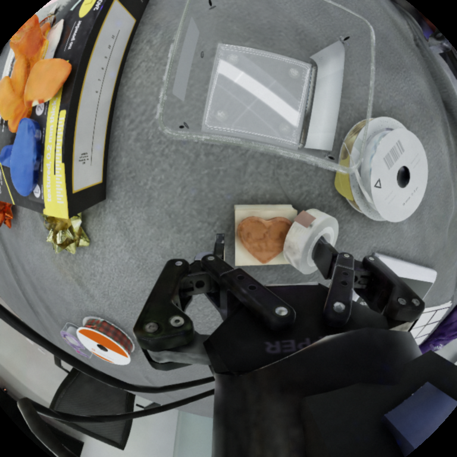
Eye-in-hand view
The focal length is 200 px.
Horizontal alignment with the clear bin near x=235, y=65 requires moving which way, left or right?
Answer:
Left.
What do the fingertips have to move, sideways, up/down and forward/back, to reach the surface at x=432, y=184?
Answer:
22.9cm right, then 6.7cm up, then 1.5cm forward.
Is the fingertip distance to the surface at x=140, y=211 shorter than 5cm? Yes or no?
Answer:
No.
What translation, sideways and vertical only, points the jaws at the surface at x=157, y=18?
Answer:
9.8cm left, then 21.1cm up.
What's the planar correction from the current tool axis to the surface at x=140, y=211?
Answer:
11.6cm left, then 2.2cm up.
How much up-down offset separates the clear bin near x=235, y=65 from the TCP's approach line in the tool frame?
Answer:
14.6cm up.
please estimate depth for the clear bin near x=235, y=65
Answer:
12.0cm.
